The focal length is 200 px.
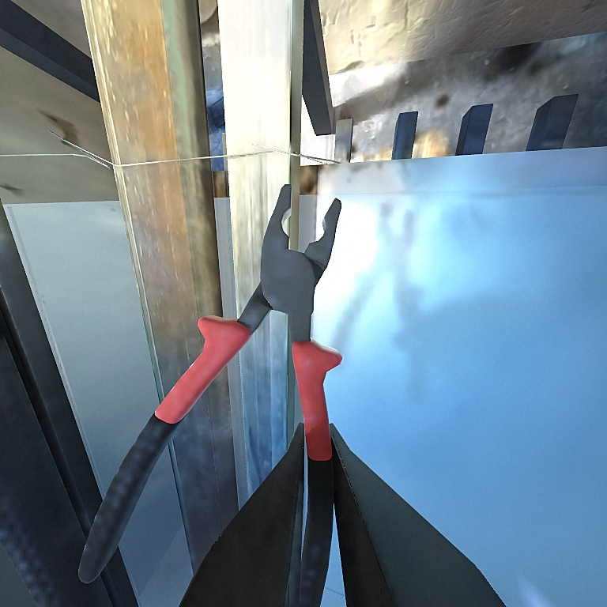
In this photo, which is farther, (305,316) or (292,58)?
(292,58)

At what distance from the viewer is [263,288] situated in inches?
3.50

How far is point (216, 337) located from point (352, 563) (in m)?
0.09

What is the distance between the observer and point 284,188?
91 mm

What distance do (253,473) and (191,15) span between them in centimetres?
45.7

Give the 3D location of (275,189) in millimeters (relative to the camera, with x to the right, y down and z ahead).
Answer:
(-23, -92, 160)

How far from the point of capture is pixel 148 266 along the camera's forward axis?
20.1 centimetres

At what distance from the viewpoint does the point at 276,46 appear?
0.448 feet

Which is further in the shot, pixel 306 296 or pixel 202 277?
pixel 202 277

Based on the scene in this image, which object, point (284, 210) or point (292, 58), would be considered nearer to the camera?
point (284, 210)

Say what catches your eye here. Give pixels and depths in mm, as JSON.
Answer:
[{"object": "red handled pliers", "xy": [286, 283], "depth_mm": 89}, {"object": "small grey metal bar", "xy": [348, 126], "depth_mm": 169}]

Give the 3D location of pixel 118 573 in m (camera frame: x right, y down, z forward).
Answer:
(-0.447, 0.654, 0.482)

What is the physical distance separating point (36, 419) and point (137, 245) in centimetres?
41.6

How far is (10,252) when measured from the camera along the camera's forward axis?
0.29m

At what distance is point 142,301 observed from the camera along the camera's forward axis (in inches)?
8.47

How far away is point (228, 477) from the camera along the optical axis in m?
0.29

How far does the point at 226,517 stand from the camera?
0.30 metres

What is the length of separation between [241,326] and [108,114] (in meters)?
0.24
